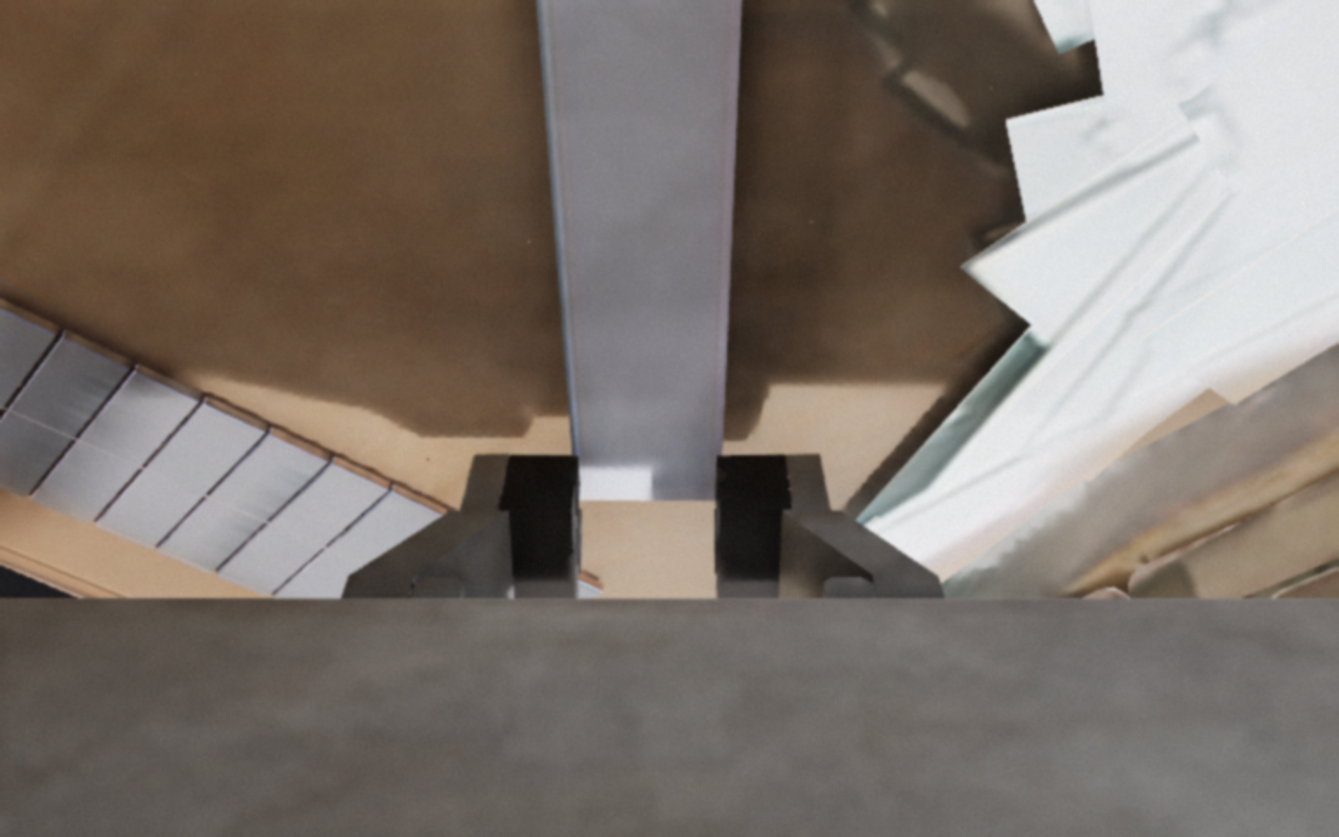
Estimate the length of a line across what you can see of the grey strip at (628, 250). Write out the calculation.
Physical span ≈ 2.1 cm
Opposite edges: (556, 250), (730, 250)
Span in the image = 730 − 556 = 174 px
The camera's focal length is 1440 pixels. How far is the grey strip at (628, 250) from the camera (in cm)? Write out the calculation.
Distance = focal length × physical span / span in the image = 1440 × 2.1 / 174 = 17.4 cm
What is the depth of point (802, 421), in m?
0.215
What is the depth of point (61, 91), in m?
0.172
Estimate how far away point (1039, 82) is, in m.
0.169
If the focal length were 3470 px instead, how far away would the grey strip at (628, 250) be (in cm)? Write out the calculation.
Distance = focal length × physical span / span in the image = 3470 × 2.1 / 174 = 41.9 cm
